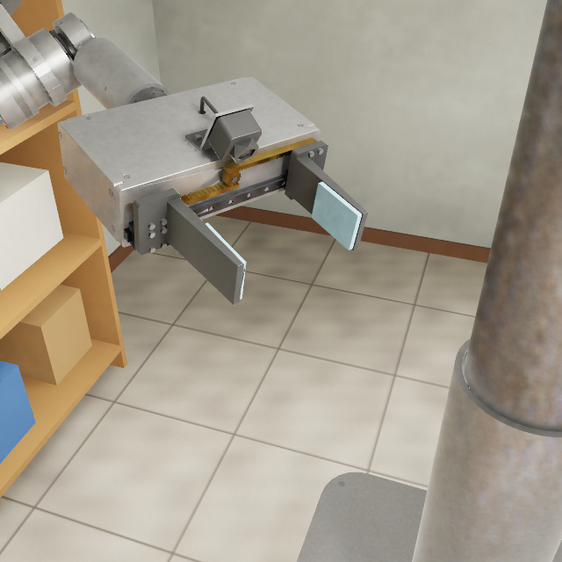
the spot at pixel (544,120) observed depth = 0.46 m
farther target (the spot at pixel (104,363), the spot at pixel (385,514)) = The spot at pixel (104,363)
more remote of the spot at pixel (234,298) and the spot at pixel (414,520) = The spot at pixel (414,520)
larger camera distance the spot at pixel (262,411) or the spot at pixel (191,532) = The spot at pixel (262,411)
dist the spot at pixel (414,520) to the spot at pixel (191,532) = 0.67 m
